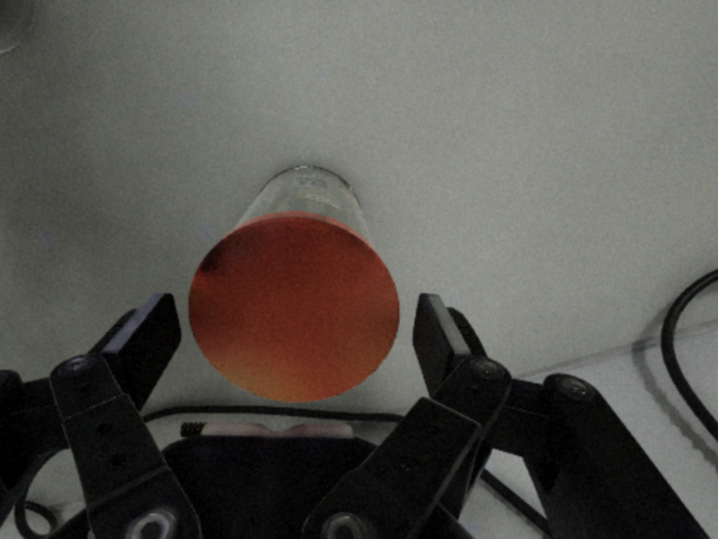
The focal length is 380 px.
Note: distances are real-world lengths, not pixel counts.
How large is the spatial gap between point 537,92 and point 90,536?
280mm

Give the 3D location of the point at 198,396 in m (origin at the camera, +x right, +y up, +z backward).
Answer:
(-0.138, -0.107, -0.307)

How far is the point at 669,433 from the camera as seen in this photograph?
256mm

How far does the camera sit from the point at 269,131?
232mm

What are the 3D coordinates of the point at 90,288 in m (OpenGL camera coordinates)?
(-0.201, -0.014, -0.261)

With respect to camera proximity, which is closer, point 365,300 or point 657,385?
point 365,300

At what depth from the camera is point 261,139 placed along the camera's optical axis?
0.767 ft

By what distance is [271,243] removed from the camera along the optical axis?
12.2cm

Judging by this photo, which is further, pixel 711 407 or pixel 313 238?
pixel 711 407

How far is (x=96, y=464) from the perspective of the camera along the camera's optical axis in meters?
0.06

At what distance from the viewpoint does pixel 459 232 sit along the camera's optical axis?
271mm

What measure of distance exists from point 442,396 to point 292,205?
3.50 inches

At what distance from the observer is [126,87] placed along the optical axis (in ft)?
0.70

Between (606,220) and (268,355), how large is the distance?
0.832 feet

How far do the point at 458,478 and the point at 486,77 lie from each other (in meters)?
0.23

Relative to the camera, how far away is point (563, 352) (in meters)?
0.32

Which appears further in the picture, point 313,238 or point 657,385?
point 657,385
